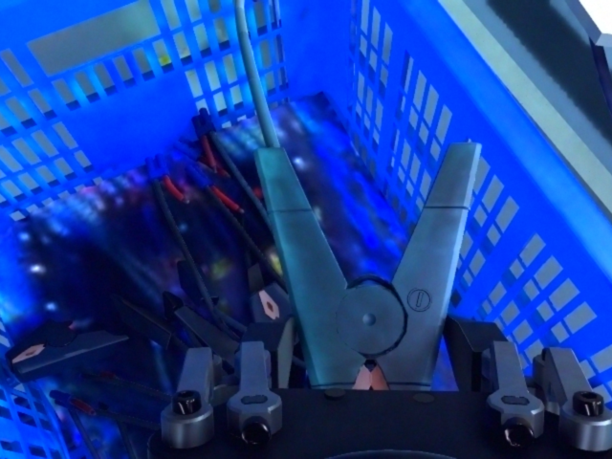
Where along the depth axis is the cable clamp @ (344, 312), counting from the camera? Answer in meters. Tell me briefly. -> Close to 0.218 m.
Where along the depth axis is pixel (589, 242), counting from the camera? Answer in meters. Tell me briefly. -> Close to 0.354 m.
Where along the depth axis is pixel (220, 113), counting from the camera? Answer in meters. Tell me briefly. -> Close to 0.643 m.
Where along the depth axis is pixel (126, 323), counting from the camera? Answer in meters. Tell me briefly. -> Close to 0.586 m.
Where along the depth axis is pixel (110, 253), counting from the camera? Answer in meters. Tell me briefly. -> Close to 0.602 m.
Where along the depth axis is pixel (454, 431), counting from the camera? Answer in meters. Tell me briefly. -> Close to 0.124 m.
